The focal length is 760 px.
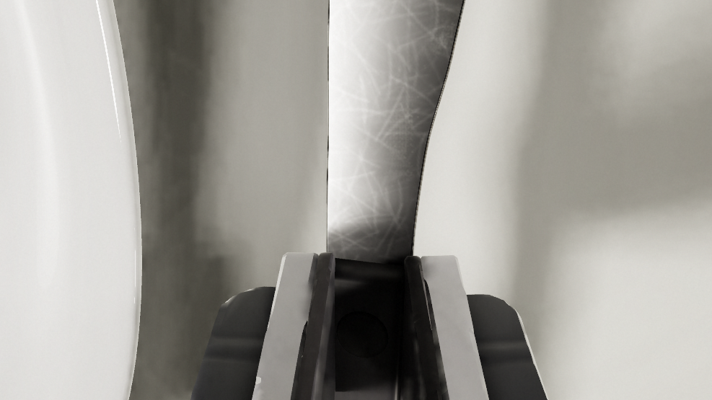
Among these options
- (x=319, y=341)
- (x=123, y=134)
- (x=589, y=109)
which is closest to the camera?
(x=319, y=341)

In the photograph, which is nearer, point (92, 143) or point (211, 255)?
point (92, 143)

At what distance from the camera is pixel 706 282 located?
0.429 ft

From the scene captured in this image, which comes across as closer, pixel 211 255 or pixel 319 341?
pixel 319 341

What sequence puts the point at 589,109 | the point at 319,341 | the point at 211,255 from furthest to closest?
the point at 211,255, the point at 589,109, the point at 319,341

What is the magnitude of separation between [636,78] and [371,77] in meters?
0.051

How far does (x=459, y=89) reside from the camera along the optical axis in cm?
12.8

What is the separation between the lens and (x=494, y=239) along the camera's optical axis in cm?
13.7

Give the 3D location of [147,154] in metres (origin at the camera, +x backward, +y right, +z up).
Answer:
(-0.148, -0.041, 0.009)

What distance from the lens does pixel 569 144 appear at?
127mm

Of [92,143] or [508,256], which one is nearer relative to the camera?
[92,143]

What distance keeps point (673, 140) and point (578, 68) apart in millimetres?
19

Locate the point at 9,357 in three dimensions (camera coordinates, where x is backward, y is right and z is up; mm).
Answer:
(-151, -69, -31)

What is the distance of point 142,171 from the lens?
15.0 cm

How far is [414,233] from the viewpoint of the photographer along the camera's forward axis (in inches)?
3.84

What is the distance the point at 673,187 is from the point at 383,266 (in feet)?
0.184

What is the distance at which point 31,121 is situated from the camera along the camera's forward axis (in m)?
0.142

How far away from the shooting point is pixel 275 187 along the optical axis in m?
0.144

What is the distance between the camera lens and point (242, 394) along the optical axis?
77mm

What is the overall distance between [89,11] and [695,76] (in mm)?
89

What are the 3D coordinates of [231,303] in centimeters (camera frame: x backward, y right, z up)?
(-9.3, -1.5, -1.3)
